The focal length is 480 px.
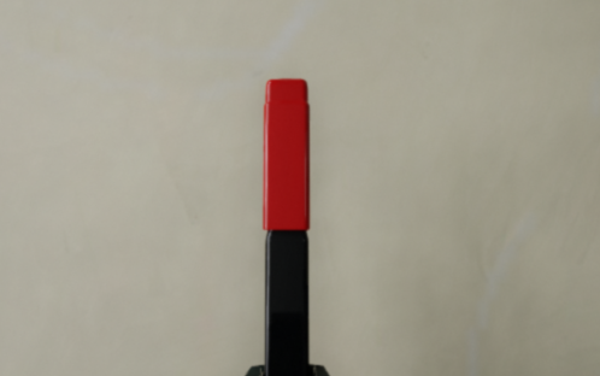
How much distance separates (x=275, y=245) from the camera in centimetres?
10.6

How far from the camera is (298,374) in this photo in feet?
0.338

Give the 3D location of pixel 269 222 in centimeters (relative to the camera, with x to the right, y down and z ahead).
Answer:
(-0.7, 0.8, 10.7)

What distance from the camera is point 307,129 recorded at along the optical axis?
110 millimetres

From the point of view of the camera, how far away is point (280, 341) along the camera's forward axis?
10.4 centimetres

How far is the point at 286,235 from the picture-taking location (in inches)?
4.20

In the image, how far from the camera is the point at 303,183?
108 mm

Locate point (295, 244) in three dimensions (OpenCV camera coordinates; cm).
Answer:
(-0.1, 1.2, 10.6)

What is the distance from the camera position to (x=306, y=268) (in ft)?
0.348

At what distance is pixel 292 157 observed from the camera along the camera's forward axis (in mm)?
108

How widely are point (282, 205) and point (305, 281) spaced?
0.69 inches

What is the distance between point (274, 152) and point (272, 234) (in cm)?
1.8

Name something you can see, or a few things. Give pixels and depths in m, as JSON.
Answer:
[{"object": "black marker", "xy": [295, 319], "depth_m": 0.104}, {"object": "red marker cap", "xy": [292, 187], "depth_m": 0.107}]

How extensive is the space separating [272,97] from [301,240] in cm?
3.3
